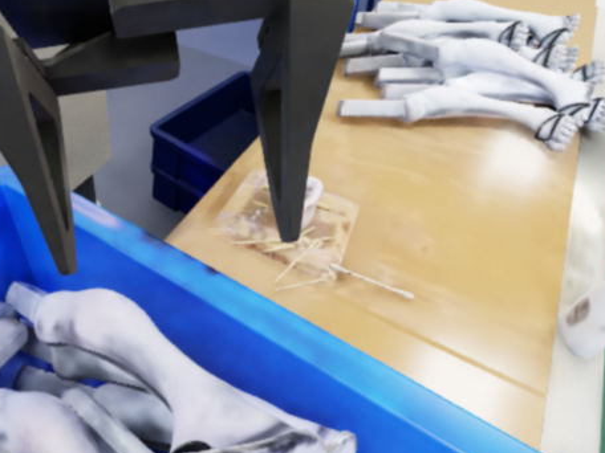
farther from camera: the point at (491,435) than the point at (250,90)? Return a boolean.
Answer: false
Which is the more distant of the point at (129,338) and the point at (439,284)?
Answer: the point at (439,284)
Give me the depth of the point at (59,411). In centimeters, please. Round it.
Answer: 23 cm
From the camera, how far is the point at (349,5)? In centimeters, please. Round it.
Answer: 15 cm
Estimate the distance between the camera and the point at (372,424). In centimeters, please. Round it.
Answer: 26 cm
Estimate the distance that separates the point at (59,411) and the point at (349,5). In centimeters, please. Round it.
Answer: 24 cm
